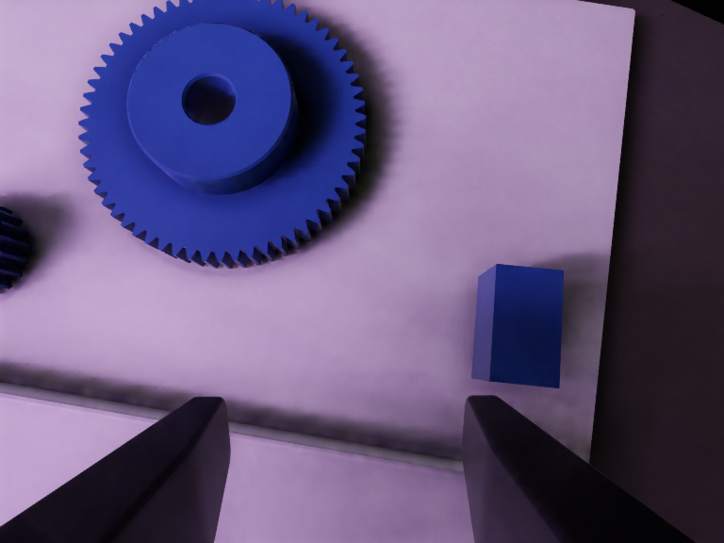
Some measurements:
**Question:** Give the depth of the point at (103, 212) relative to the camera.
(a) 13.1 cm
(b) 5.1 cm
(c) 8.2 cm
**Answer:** (a)

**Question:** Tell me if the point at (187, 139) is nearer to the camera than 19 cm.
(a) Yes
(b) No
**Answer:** (a)

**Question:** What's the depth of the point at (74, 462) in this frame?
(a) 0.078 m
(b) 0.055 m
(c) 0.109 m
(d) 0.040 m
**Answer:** (c)

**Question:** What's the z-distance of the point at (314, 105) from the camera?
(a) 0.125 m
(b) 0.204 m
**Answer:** (a)

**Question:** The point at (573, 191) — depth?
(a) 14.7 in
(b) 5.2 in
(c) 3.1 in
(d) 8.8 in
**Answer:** (b)

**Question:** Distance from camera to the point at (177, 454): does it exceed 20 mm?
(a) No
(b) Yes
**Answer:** (b)

